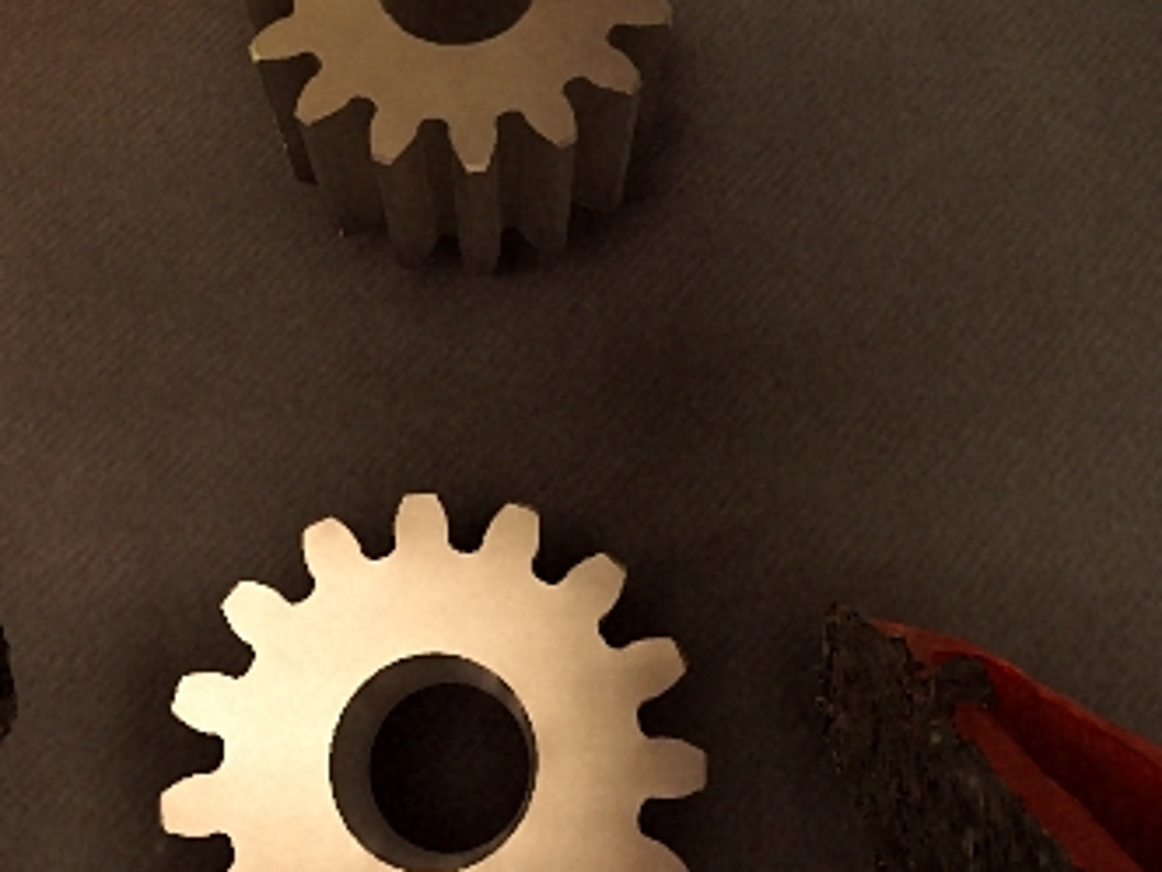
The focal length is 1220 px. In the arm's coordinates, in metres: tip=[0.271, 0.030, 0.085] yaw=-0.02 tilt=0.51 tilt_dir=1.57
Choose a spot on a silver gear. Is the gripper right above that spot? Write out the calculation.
Silver gear: pixel (397, 47)
Going straight down, the gripper lands at: (435, 713)
Error right in the picture ≈ -0.003 m
Error up in the picture ≈ 0.059 m
Picture right, in the arm's axes = (cos(yaw), sin(yaw)) = (cos(-0.02), sin(-0.02)) = (1.000, -0.020)
Picture up, in the arm's axes = (-sin(yaw), cos(yaw)) = (0.020, 1.000)
Move = error right × picture right + error up × picture up = -0.003 × (1.000, -0.020) + 0.059 × (0.020, 1.000) = (-0.002, 0.059) m
New position = tip + move = (0.271, 0.030) + (-0.002, 0.059) = (0.269, 0.089) m
Length of the move = √((-0.002)² + 0.059²) = 0.059 m
Lined up (within 0.02 m)? 0.059 ≥ 0.02, so no
